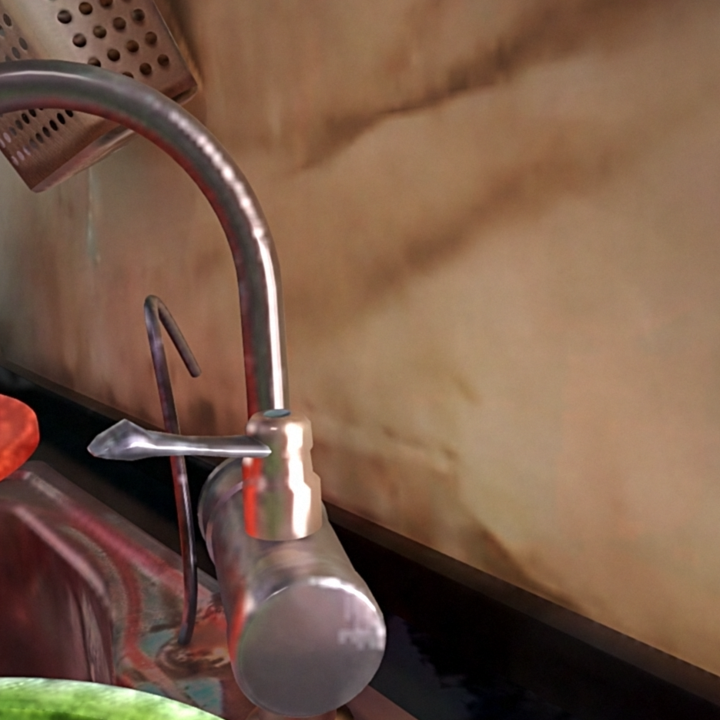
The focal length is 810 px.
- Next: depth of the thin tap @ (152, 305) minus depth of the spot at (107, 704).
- about 8.4 in
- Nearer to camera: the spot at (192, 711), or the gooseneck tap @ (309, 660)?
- the spot at (192, 711)
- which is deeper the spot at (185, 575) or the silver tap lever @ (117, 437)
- the spot at (185, 575)
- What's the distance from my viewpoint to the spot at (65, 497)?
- about 27.2 in
